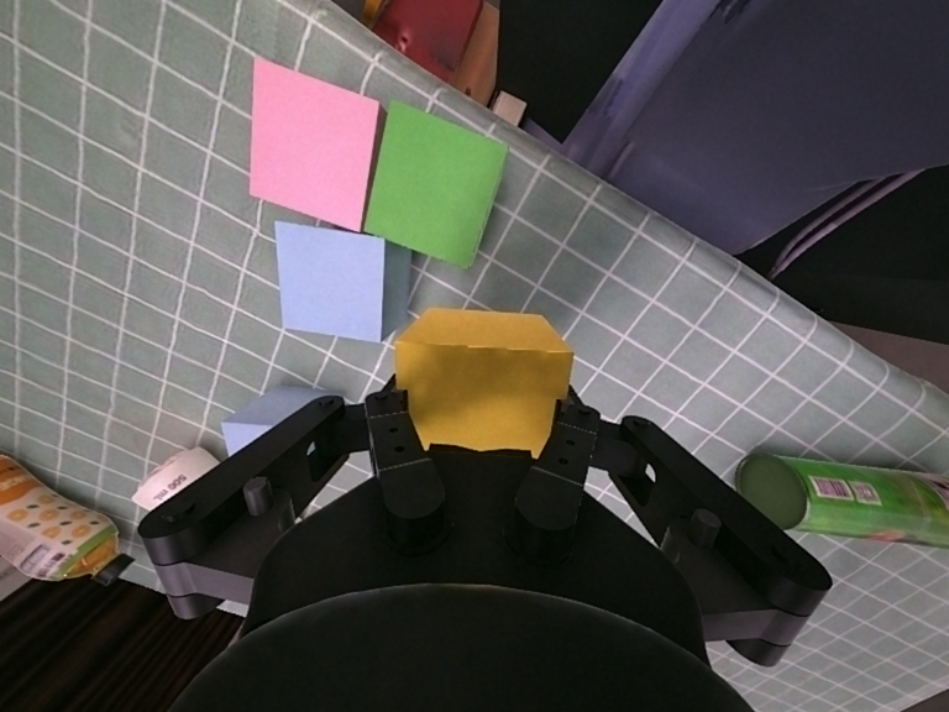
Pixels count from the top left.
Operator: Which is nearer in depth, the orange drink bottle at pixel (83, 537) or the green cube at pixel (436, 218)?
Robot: the green cube
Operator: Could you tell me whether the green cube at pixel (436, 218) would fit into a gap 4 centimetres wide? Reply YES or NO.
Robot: NO
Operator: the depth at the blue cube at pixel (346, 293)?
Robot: 19 centimetres
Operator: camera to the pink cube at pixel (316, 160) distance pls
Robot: 17 centimetres
